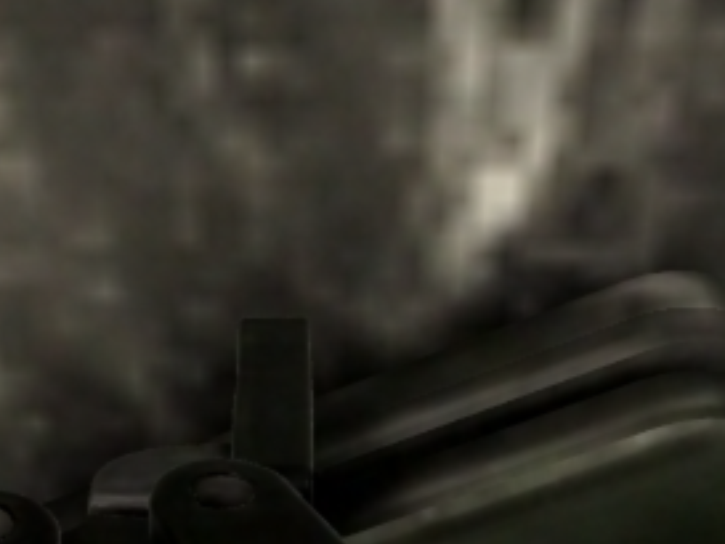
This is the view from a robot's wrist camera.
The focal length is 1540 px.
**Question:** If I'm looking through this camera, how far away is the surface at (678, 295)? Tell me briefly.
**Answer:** 163 mm or so.

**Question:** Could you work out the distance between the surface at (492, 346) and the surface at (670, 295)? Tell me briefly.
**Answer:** It's about 20 mm.

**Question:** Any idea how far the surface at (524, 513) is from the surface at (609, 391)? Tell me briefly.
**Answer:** Roughly 15 mm in a straight line.

